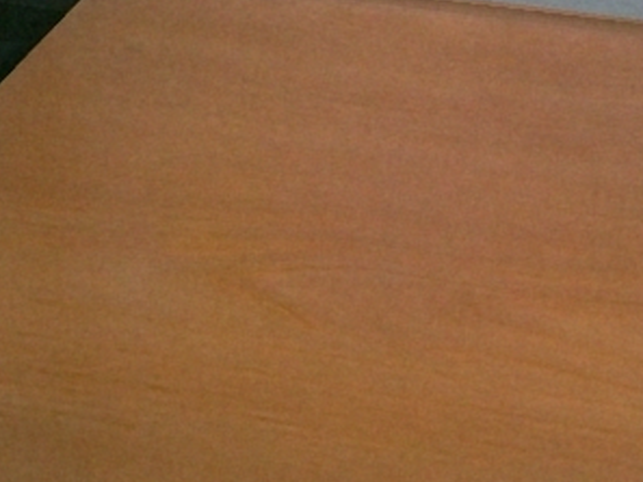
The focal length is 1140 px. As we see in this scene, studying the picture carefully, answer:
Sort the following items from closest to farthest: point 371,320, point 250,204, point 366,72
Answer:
point 371,320, point 250,204, point 366,72

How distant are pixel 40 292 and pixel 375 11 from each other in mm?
211

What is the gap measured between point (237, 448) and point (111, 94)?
0.18m

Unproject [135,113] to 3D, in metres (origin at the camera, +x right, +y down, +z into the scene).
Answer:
(-0.063, -0.044, 0.397)

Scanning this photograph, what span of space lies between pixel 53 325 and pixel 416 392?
9.8cm

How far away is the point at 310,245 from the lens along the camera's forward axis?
0.34m

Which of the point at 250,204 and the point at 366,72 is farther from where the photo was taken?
the point at 366,72

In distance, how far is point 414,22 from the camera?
46.2cm

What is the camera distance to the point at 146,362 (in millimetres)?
295

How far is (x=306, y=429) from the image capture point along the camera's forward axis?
0.905 feet

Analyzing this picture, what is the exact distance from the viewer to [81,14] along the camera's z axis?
459mm

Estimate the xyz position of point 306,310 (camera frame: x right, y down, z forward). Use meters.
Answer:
(-0.004, 0.019, 0.312)

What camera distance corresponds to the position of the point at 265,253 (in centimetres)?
33.3

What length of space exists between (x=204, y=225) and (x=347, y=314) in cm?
5.8

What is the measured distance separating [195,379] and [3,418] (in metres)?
0.05

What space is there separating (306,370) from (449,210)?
0.09 meters

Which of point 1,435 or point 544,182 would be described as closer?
point 1,435

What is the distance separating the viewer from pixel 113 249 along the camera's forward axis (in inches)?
13.12

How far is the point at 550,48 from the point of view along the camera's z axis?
44.6 centimetres

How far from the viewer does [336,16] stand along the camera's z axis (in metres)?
0.47

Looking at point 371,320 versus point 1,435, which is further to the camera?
point 371,320

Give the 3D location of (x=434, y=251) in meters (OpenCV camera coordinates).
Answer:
(0.033, 0.003, 0.335)

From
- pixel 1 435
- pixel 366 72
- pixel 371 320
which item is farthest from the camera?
pixel 366 72
